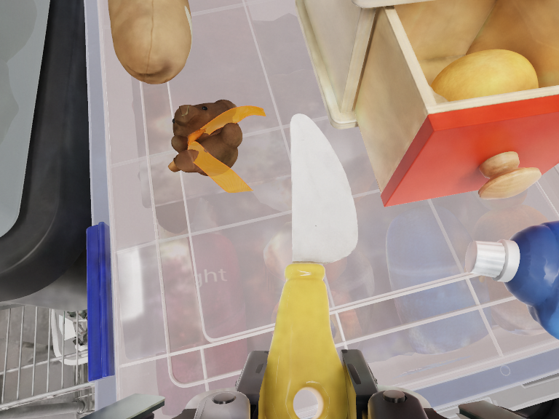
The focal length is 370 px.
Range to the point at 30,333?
122.3 centimetres
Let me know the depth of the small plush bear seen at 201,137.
25.4 centimetres
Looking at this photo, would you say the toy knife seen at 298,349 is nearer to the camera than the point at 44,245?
Yes
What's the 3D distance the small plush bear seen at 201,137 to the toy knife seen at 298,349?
17.9 centimetres
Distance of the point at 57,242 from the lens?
32.0 centimetres
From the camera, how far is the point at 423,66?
29.0 centimetres
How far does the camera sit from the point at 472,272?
21.3 centimetres
